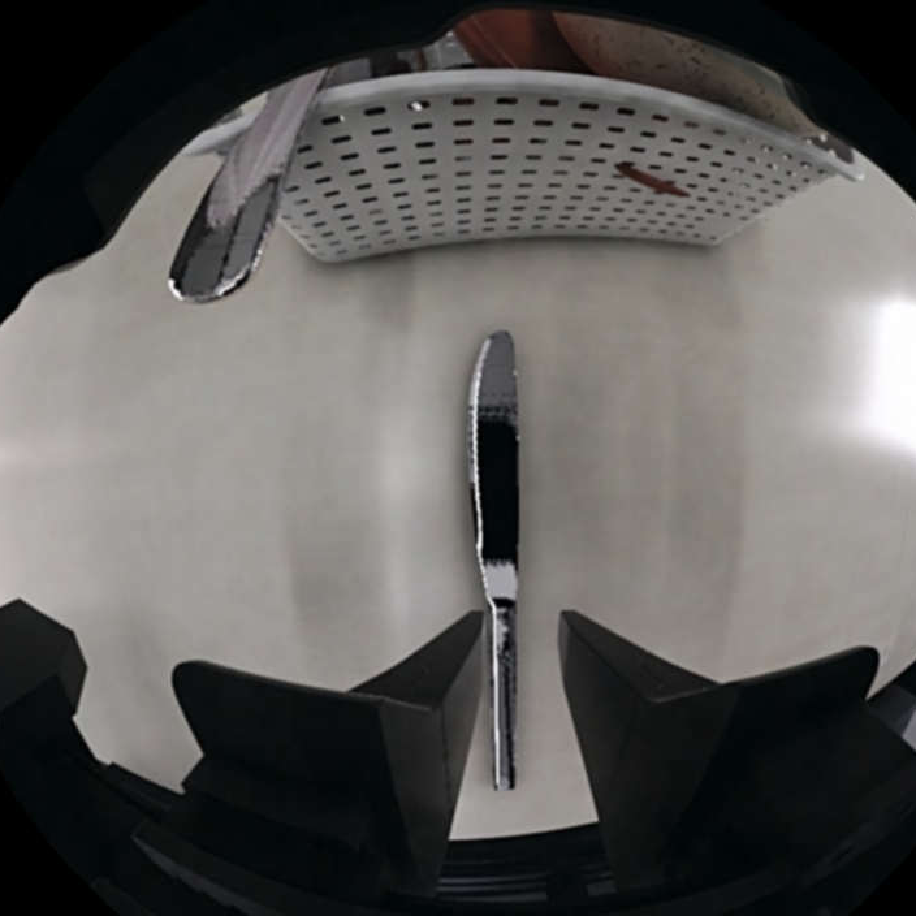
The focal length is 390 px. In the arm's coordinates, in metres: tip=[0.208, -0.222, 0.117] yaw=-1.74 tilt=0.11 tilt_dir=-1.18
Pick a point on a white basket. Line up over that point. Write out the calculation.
White basket: pixel (510, 190)
Going straight down, the gripper lands at: (505, 579)
Error right in the image ≈ -0.003 m
Error up in the image ≈ 0.133 m
Image right, in the arm's axes = (cos(yaw), sin(yaw)) = (cos(-1.74), sin(-1.74)) = (-0.168, -0.986)
Image up, in the arm's axes = (-sin(yaw), cos(yaw)) = (0.986, -0.168)
Move = error right × image right + error up × image up = -0.003 × (-0.168, -0.986) + 0.133 × (0.986, -0.168) = (0.132, -0.019) m
Target = tip + move = (0.208, -0.222) + (0.132, -0.019) = (0.340, -0.241) m
Distance to move = √(0.132² + (-0.019)²) = 0.133 m
Lined up already (within 0.02 m)? 0.133 ≥ 0.02, so no
